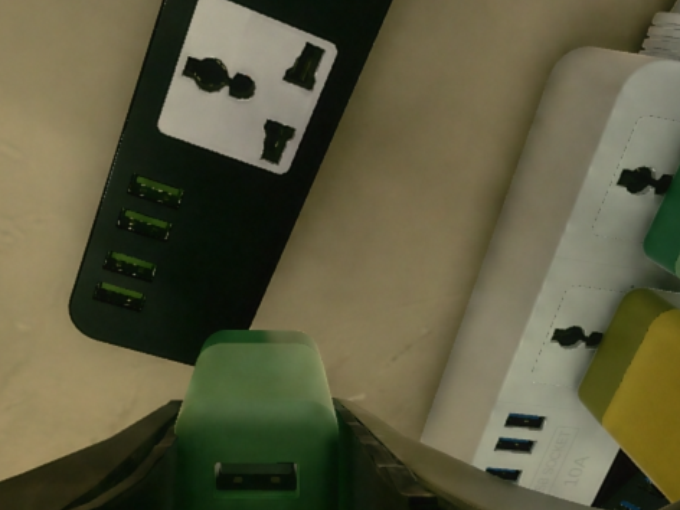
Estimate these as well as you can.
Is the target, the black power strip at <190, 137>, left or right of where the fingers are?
Left.

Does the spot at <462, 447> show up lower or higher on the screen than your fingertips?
Lower.

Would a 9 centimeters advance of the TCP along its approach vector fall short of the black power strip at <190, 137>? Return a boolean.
False

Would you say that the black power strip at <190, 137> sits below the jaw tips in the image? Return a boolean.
False.

